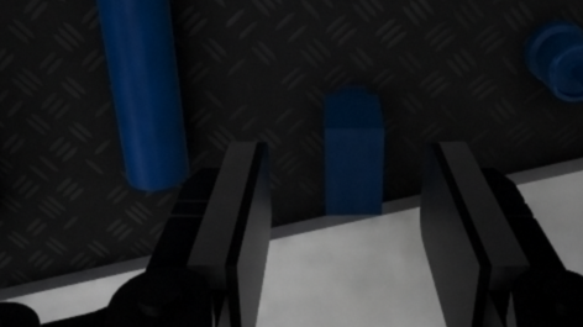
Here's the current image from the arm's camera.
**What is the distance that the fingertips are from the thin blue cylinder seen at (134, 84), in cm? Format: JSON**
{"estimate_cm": 5.3}

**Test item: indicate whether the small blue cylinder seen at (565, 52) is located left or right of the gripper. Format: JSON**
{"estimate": "right"}

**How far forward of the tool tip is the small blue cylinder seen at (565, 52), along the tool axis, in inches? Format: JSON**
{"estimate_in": 0.9}

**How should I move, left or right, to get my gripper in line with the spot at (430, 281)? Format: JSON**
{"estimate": "right"}

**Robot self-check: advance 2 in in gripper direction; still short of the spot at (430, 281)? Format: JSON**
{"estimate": false}

